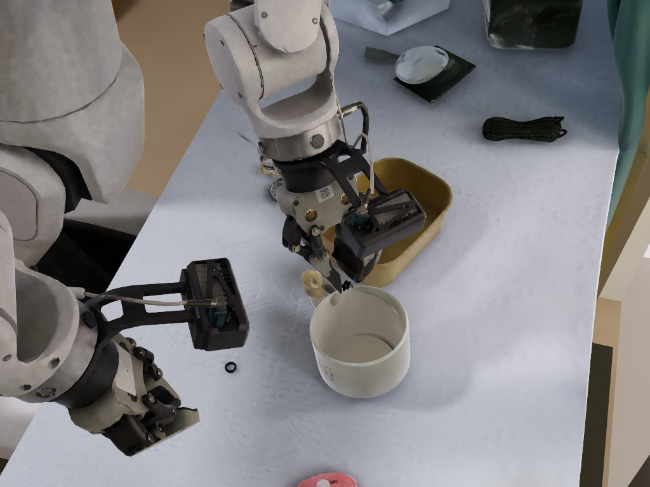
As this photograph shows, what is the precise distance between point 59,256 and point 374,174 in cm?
94.8

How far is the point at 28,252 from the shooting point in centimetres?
112.4

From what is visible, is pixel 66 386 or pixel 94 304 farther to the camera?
pixel 94 304

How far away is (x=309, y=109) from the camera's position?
0.679m

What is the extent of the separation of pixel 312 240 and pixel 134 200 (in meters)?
0.949

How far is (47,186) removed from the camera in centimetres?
99.0

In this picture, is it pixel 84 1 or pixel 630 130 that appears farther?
pixel 630 130

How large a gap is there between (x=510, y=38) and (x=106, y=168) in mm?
654

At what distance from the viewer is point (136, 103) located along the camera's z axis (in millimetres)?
1022

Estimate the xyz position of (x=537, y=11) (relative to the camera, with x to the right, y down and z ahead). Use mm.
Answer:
(324, -353, 1160)

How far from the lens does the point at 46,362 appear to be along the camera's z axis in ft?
1.541

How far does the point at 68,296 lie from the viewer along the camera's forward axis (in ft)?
1.631

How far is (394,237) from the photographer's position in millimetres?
653

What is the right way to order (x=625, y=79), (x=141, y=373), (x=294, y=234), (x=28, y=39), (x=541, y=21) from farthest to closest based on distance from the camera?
(x=541, y=21) → (x=625, y=79) → (x=28, y=39) → (x=294, y=234) → (x=141, y=373)

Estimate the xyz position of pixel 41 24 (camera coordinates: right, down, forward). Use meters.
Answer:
(-0.297, -0.230, 0.800)

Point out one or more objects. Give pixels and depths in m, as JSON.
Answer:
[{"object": "white mug", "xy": [359, 349], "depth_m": 0.883}, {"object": "white dish", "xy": [421, 64], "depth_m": 1.139}]

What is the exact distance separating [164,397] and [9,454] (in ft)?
2.636

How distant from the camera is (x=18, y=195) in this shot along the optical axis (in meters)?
1.005
